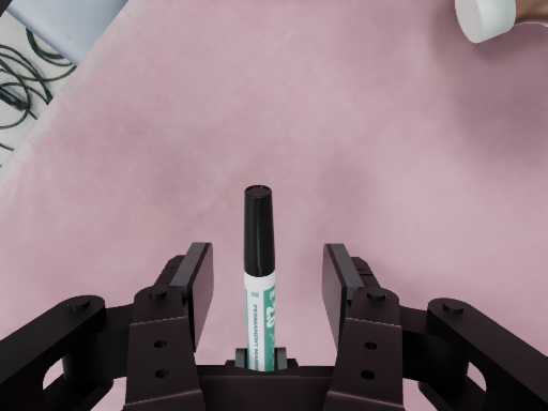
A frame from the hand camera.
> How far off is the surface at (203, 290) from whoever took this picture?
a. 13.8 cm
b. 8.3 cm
a
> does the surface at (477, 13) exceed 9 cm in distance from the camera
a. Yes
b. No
a
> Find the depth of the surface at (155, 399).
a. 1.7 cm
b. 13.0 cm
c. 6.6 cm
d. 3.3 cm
c
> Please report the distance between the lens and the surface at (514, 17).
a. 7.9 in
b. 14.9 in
a
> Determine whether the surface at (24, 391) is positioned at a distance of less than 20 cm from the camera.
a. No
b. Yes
b
